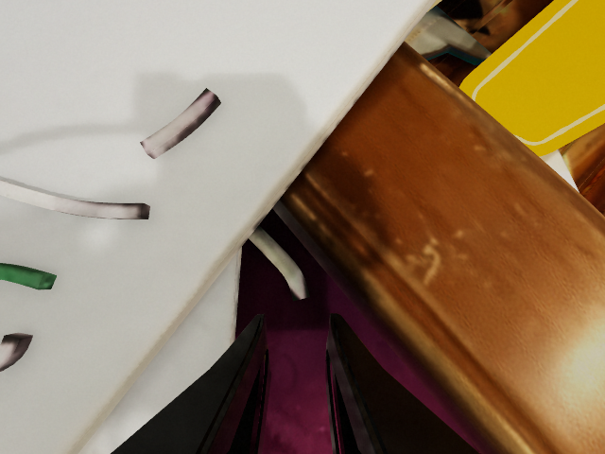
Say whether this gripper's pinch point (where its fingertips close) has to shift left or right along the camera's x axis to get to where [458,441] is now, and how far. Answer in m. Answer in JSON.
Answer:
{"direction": "right", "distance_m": 0.028}

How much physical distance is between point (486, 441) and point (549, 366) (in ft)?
0.13

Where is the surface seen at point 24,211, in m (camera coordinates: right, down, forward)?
(-0.121, -0.007, 0.108)

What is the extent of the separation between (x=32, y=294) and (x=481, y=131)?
209 mm

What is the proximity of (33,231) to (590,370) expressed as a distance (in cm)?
23.5

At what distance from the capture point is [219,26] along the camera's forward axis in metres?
0.12

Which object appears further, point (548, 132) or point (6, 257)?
point (548, 132)

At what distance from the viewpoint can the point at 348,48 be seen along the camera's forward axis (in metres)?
0.11

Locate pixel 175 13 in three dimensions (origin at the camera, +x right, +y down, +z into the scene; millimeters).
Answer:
(-64, -107, 124)

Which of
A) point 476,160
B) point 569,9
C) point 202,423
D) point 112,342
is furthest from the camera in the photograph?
point 569,9

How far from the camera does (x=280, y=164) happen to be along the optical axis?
105mm

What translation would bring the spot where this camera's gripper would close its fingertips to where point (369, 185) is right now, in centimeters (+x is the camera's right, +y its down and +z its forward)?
(3.3, -5.8, 1.8)

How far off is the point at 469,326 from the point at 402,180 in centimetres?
6.7

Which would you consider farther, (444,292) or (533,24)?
(533,24)

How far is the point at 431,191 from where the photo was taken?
11.2cm

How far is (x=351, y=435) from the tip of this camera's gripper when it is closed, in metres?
0.04

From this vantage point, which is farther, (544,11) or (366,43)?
(544,11)

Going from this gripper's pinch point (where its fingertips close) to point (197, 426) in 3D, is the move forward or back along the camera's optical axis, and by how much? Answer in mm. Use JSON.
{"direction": "back", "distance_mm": 51}

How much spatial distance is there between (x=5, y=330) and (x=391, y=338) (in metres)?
0.16

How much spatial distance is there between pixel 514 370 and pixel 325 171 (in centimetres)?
11.1

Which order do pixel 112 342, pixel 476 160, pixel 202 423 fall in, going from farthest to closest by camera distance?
pixel 476 160 → pixel 112 342 → pixel 202 423

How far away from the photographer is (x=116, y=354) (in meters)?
0.09

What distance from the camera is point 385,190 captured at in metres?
0.11

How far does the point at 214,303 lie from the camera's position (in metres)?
0.12

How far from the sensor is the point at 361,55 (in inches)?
4.43

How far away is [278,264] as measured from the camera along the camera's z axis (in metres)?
0.16

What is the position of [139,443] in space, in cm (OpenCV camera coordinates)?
(-2.6, 3.5, 4.0)
